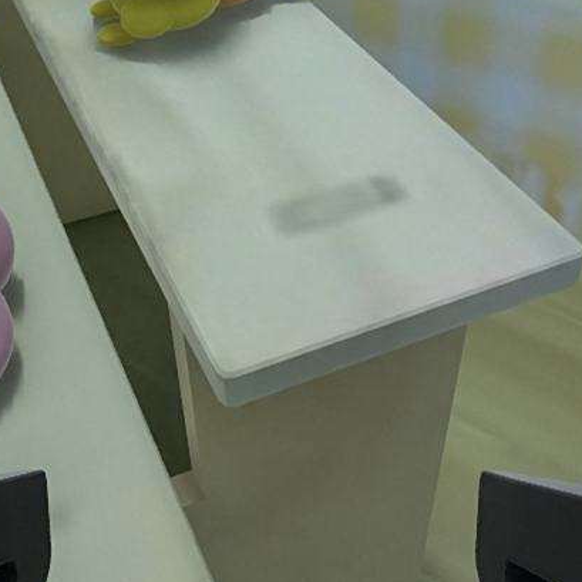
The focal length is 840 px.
the spot at (x=528, y=403) camera distance: 32.5 centimeters
viewer distance to the spot at (x=86, y=320): 20.5 centimeters
nearer of the spot at (x=372, y=370) and the spot at (x=376, y=498): the spot at (x=372, y=370)
